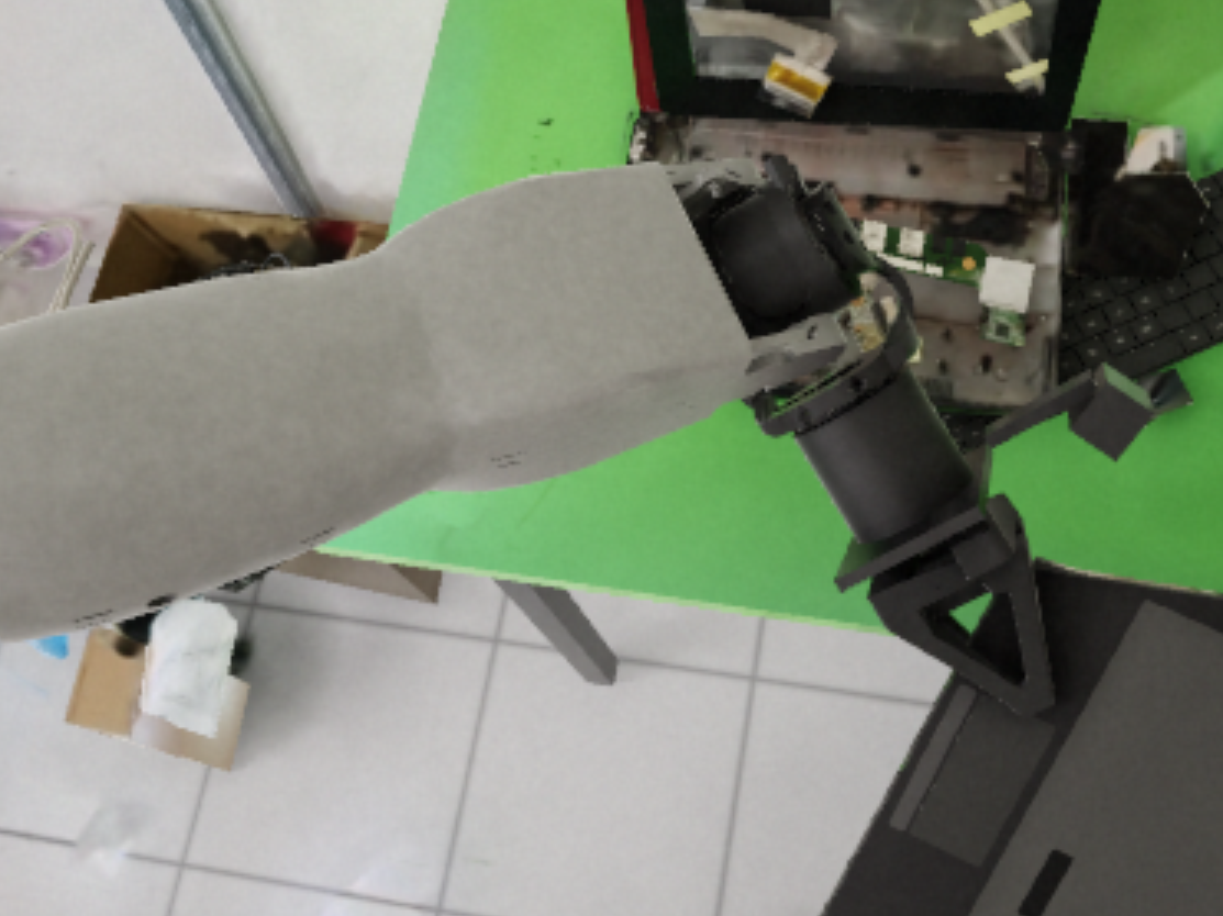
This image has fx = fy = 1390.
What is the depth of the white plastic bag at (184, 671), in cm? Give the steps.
Physical size: about 11.6 cm
Opposite edges: (174, 724), (198, 603)
Size in the image = sqrt((198 - 174)^2 + (724 - 603)^2) = 123 px
Distance from the camera = focal length * physical size / size in the image = 1390 * 11.6 / 123 = 131.1 cm
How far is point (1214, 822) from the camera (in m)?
0.595
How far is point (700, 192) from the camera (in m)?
0.555
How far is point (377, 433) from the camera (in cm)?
46.7
